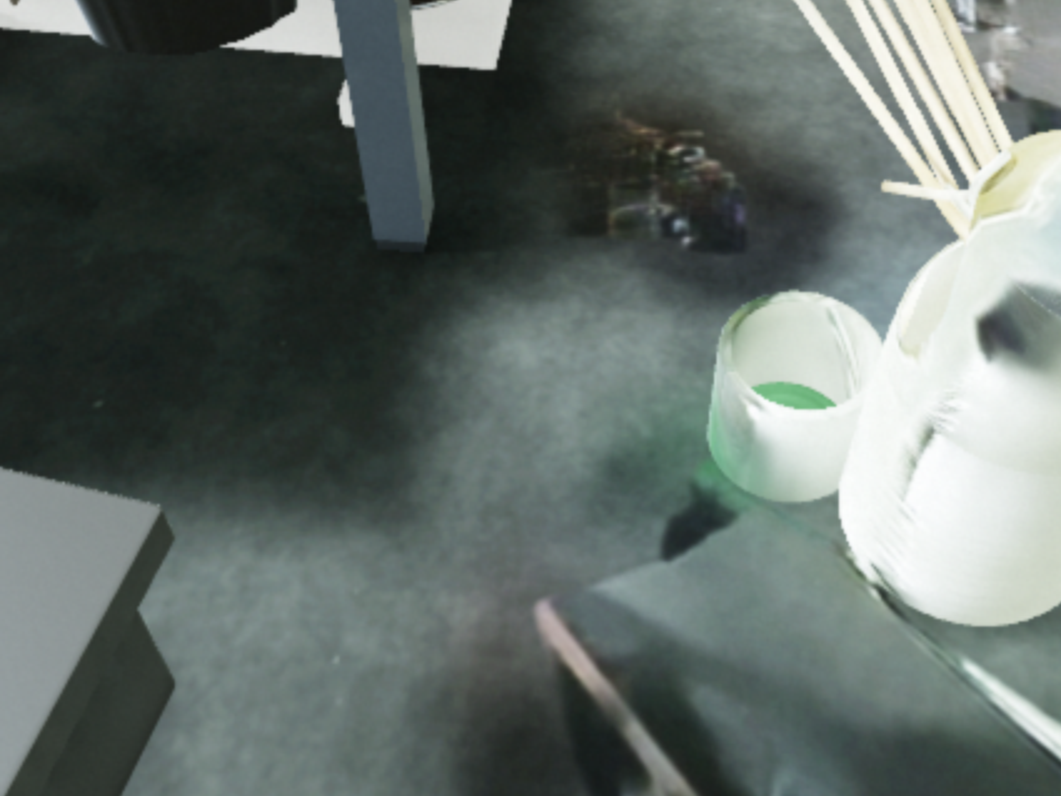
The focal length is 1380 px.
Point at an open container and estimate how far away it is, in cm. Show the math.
Location: (782, 395)
Edges: (753, 494), (816, 294)
Size in pixels = √((816 − 753)² + (494 − 294)²) = 210 px
True size ≈ 14.6 cm
Distance = focal length × true size ÷ size in pixels = 1380 × 14.6 ÷ 210 = 95.9 cm
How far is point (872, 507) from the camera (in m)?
0.875
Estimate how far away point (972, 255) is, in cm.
70.1
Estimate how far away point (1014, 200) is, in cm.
69.1
